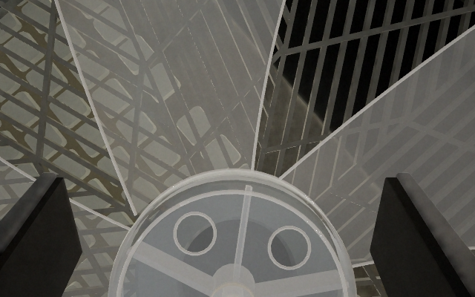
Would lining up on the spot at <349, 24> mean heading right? Yes.
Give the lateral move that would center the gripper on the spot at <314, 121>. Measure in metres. Approximately 0.041 metres to the right.
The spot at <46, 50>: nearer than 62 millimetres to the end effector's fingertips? No.
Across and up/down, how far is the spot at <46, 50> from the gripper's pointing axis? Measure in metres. Move the gripper 0.085 metres to the left and 0.024 metres up.
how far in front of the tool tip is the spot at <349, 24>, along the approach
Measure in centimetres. 9.6 centimetres or so.
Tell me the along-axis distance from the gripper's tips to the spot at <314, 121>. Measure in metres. Still 0.085 metres.
